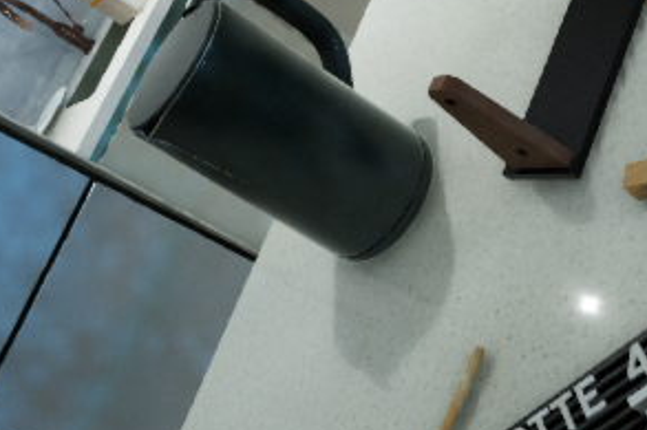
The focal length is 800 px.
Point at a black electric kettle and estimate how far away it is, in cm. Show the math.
Location: (246, 144)
Opposite edges: (168, 35), (417, 185)
Span in the image = √((417 − 168)² + (185 − 35)²) = 291 px
True span ≈ 24.3 cm
Distance = focal length × true span ÷ span in the image = 800 × 24.3 ÷ 291 = 66.8 cm
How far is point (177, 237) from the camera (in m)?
2.094
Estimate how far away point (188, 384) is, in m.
2.090
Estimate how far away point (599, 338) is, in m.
0.489
